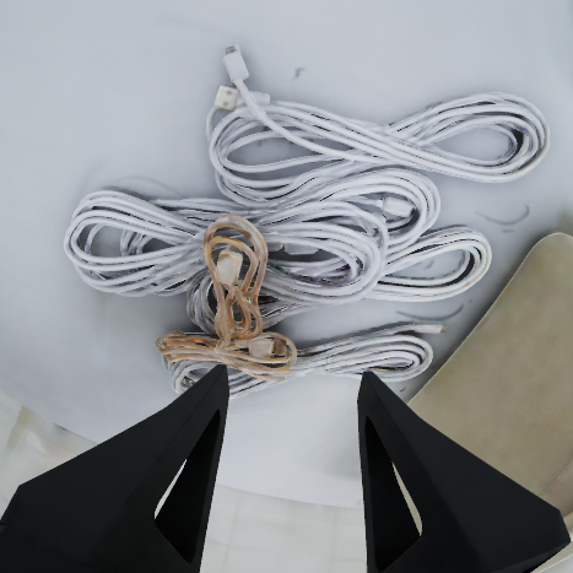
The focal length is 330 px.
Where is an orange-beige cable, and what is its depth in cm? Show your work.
Location: (223, 323)
Opposite edges: (212, 278), (263, 278)
Size in pixels = 263 - 212 = 51 px
Physical size ≈ 2.6 cm
Depth = focal length * physical size / size in pixels = 330 * 2.6 / 51 = 16.8 cm
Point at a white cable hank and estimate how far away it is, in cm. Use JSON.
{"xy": [486, 252], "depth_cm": 17.1}
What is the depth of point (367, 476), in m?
0.083
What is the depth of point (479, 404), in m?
0.173
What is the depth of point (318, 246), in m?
0.160
